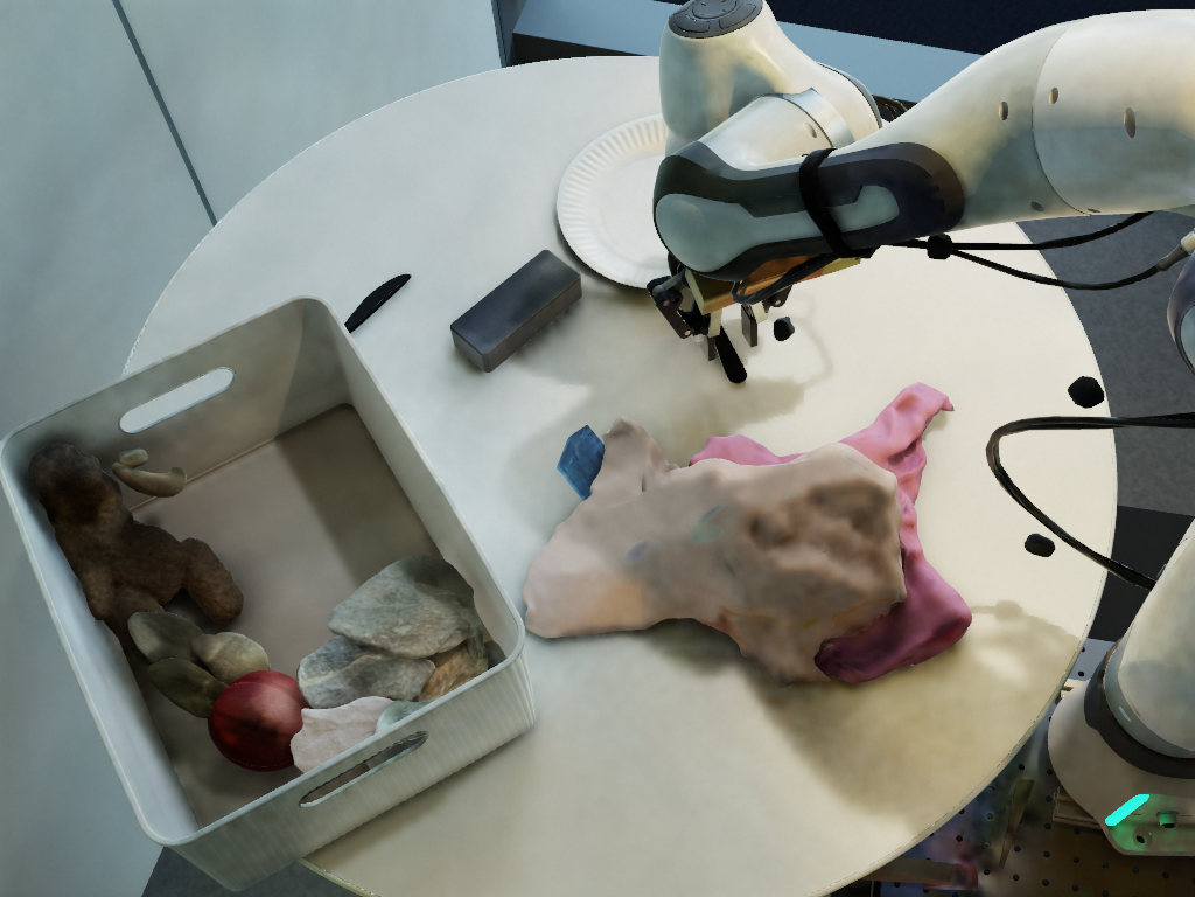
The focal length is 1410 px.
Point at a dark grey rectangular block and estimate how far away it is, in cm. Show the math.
Position in the image: (521, 322)
Endpoints: (464, 353), (570, 266)
Size in pixels = sqrt((570 - 464)^2 + (353 - 266)^2) = 137 px
Real size: about 13.1 cm
Distance from the camera = focal length * real size / size in pixels = 1410 * 13.1 / 137 = 134.8 cm
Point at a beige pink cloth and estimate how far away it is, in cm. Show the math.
Position in the image: (818, 510)
Endpoints: (571, 514), (905, 585)
Size in pixels = sqrt((905 - 571)^2 + (585 - 514)^2) = 341 px
Real size: about 28.4 cm
Distance from the camera = focal length * real size / size in pixels = 1410 * 28.4 / 341 = 117.4 cm
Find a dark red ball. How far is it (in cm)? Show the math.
Position in the image: (246, 694)
Endpoints: (189, 713), (258, 644)
Size in pixels = sqrt((258 - 189)^2 + (713 - 644)^2) = 98 px
Real size: about 7.6 cm
Distance from the camera = focal length * real size / size in pixels = 1410 * 7.6 / 98 = 109.3 cm
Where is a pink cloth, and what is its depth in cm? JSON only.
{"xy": [929, 605], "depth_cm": 114.2}
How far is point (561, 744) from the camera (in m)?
1.124
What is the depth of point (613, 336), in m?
1.323
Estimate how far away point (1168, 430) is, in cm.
249.2
